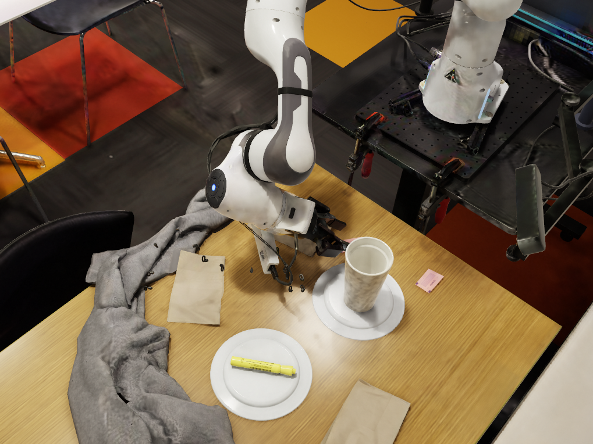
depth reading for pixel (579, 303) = 2.4 m
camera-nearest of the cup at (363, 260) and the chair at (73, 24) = The cup
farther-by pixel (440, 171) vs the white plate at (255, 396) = 0.2 m
